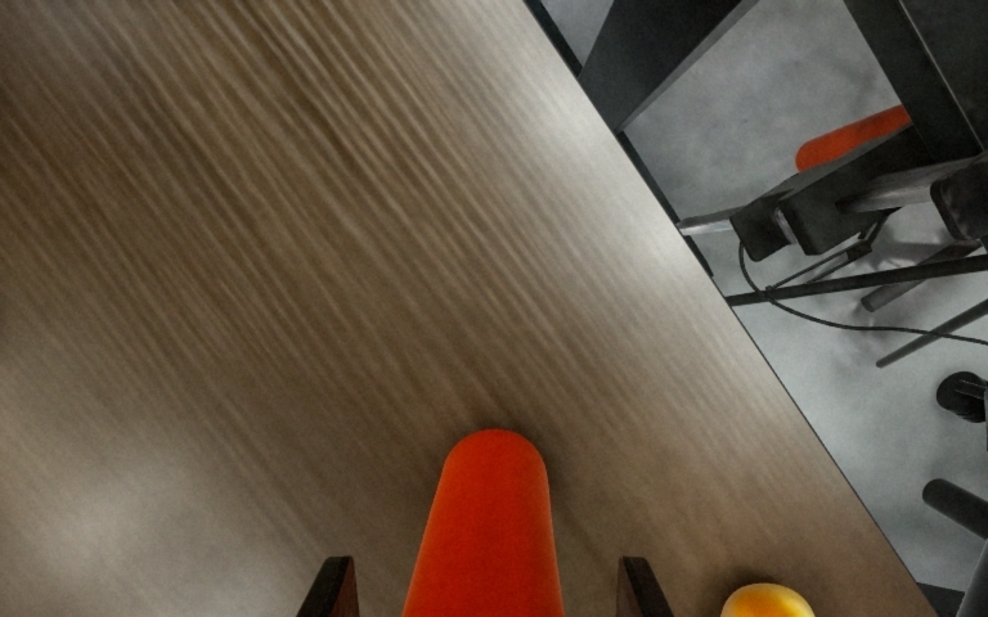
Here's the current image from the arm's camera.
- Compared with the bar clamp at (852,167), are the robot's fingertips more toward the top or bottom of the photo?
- The robot's fingertips are nearer the bottom of the photo than the bar clamp at (852,167).
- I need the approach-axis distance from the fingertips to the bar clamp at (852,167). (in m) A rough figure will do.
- Roughly 0.06 m.
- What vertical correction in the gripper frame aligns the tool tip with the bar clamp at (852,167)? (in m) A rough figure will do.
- It's 0.11 m up in the gripper's frame.
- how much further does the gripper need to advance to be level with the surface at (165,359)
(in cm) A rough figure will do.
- Still 5 cm.
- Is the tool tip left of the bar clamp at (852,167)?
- Yes
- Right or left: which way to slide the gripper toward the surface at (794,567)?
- Right, as far as I can tell.
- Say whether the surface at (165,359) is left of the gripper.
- Yes
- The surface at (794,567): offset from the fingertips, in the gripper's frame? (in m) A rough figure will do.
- It's 0.10 m right, 0.03 m down and 0.05 m forward.
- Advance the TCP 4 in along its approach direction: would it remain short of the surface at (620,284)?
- No
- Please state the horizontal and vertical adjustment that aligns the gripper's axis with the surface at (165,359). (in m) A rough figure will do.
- Go 0.11 m left and 0.04 m up.
